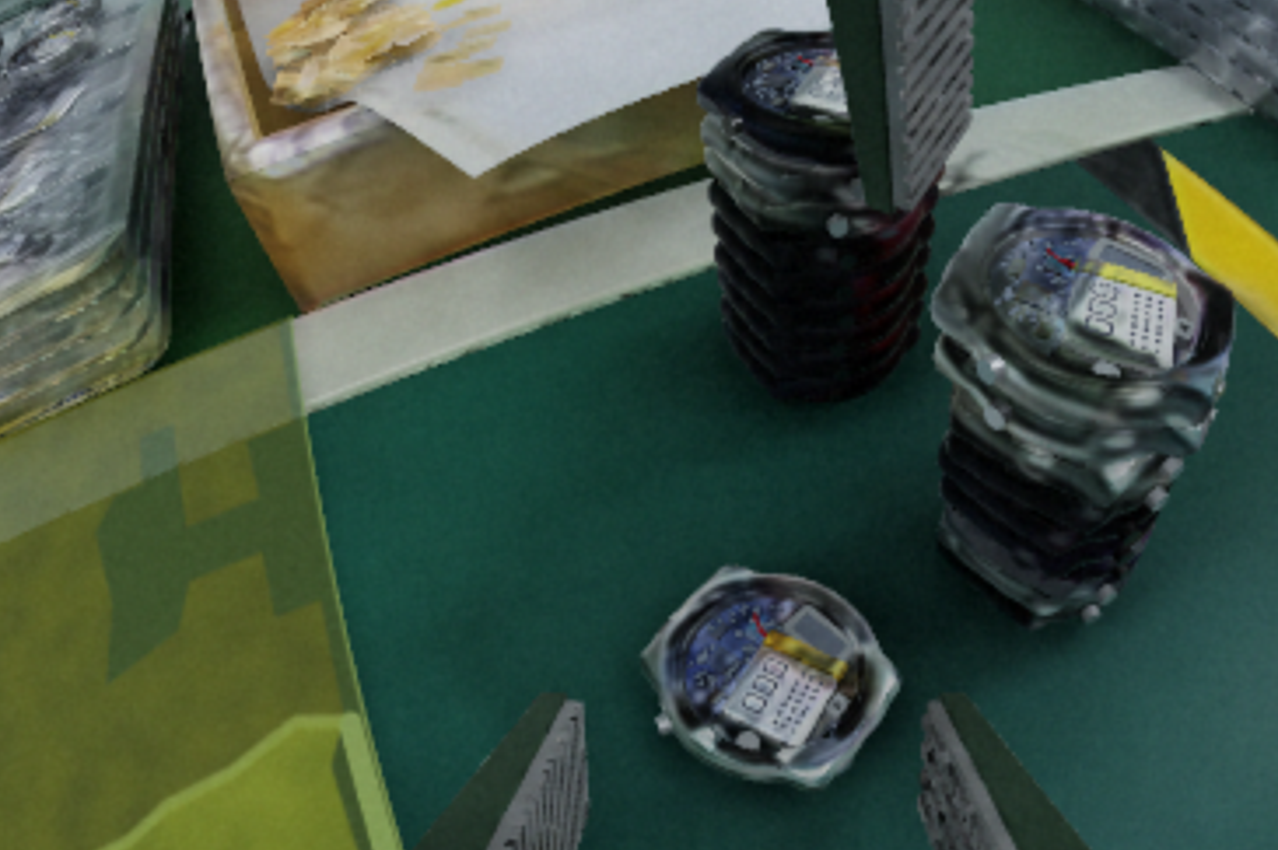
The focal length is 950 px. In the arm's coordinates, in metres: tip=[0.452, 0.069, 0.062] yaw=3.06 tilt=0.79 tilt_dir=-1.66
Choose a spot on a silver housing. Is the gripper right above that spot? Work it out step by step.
Silver housing: at (803, 722)
Where the gripper would land: (752, 792)
Gap right in the image ≈ 0.009 m
Gap up in the image ≈ 0.011 m
Image right, in the arm's axes = (cos(yaw), sin(yaw)) = (cos(3.06), sin(3.06)) = (-0.997, 0.082)
Image up, in the arm's axes = (-sin(yaw), cos(yaw)) = (-0.082, -0.997)
Move = gap right * image right + gap up * image up = 0.009 * (-0.997, 0.082) + 0.011 * (-0.082, -0.997) = (-0.010, -0.010) m
New position = tip + move = (0.452, 0.069) + (-0.010, -0.010) = (0.442, 0.059) m
Distance to move = sqrt((-0.010)^2 + (-0.010)^2) = 0.014 m
Lined up (within 0.02 m)? 0.014 < 0.02, so yes
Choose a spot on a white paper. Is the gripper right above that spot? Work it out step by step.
White paper: at (631, 5)
Where the gripper would land: (752, 792)
Gap right in the image ≈ -0.038 m
Gap up in the image ≈ 0.219 m
Image right, in the arm's axes = (cos(yaw), sin(yaw)) = (cos(3.06), sin(3.06)) = (-0.997, 0.082)
Image up, in the arm's axes = (-sin(yaw), cos(yaw)) = (-0.082, -0.997)
Move = gap right * image right + gap up * image up = -0.038 * (-0.997, 0.082) + 0.219 * (-0.082, -0.997) = (0.020, -0.221) m
New position = tip + move = (0.452, 0.069) + (0.020, -0.221) = (0.472, -0.152) m
Distance to move = sqrt(0.020^2 + (-0.221)^2) = 0.222 m
Lined up (within 0.02 m)? 0.222 >= 0.02, so no
